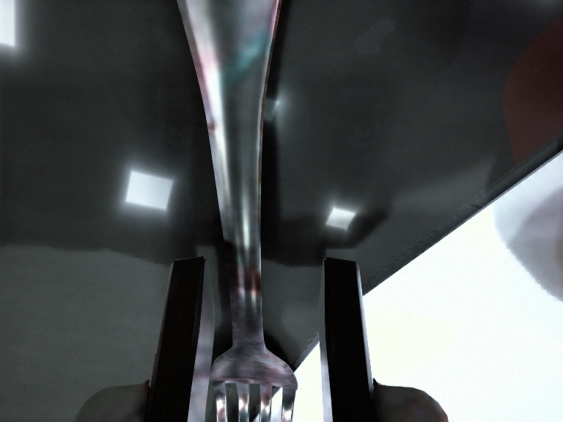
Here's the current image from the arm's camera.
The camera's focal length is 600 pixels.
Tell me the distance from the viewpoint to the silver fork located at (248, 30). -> about 9.0 centimeters
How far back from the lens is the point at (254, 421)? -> about 19.3 centimeters
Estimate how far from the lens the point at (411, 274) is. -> about 13.7 centimeters
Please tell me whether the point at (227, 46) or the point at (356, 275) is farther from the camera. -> the point at (356, 275)
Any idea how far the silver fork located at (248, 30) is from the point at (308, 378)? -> about 11.2 centimeters
